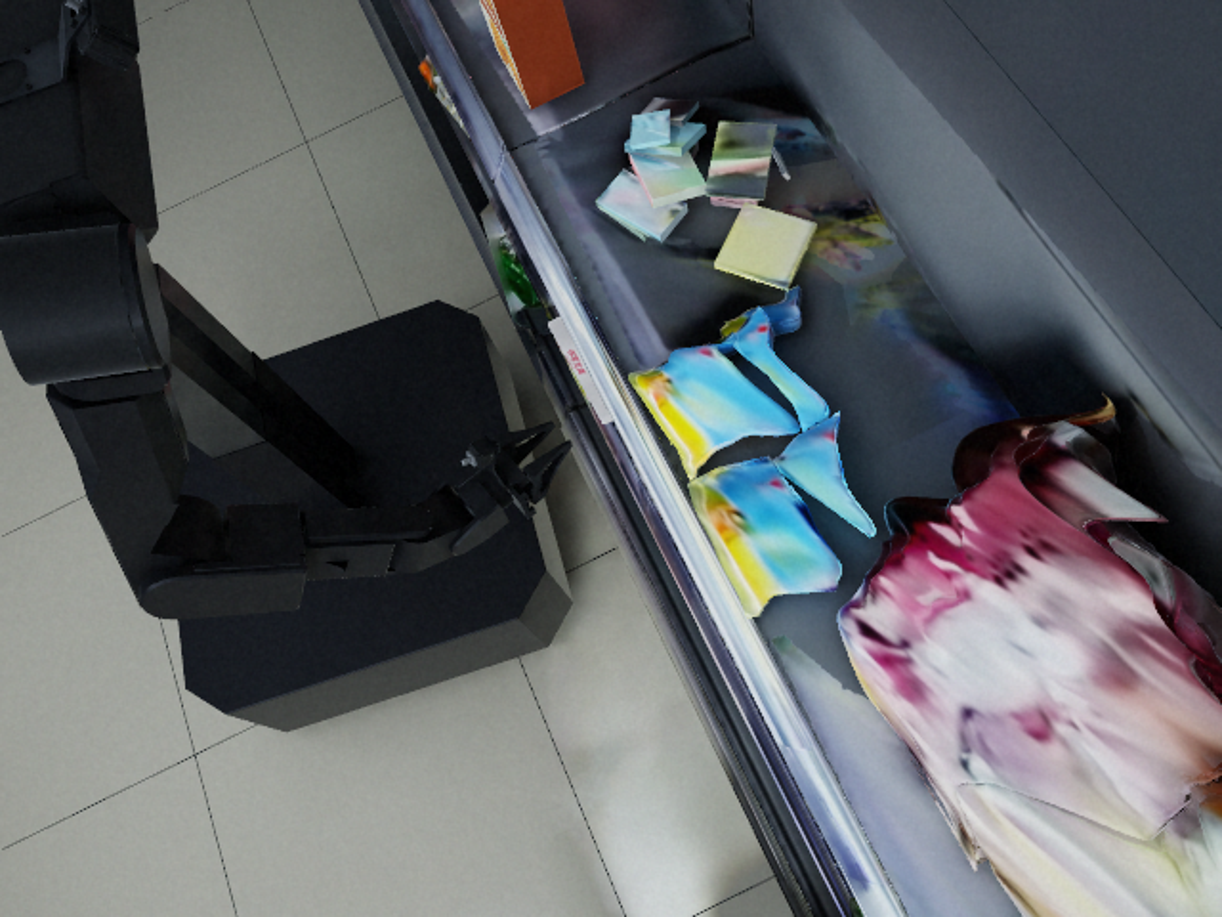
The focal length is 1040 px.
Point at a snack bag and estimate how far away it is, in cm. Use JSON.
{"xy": [1060, 631], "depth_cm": 76.6}
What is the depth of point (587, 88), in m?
1.206
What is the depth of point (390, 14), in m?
2.208
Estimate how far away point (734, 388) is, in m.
0.999
